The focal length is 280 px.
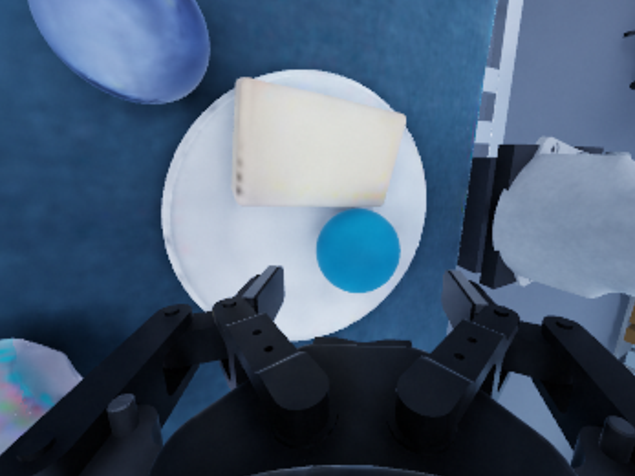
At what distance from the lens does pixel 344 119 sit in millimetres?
161

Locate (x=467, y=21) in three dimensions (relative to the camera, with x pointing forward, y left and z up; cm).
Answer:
(22.1, -13.8, 19.7)

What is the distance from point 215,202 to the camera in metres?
0.19

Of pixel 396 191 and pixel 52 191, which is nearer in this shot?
pixel 52 191

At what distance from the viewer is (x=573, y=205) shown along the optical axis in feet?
0.74

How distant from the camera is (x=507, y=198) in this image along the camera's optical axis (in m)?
0.27

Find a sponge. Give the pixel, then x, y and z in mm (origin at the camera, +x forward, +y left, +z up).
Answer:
[286,125], at (152, 14, 63)

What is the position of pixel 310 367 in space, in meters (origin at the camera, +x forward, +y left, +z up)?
(0.066, 0.000, -0.029)

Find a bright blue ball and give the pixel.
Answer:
[370,244]

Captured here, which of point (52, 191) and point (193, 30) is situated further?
point (52, 191)

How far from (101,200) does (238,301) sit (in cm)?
12.0

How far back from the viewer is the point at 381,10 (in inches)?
7.67

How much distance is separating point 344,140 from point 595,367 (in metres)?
0.15

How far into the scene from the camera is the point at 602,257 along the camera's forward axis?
0.21 meters

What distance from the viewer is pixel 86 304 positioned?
0.19 metres

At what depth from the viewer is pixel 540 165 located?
0.866ft

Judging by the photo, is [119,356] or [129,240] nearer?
[119,356]

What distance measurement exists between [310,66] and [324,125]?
6.4cm

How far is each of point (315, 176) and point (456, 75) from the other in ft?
0.60
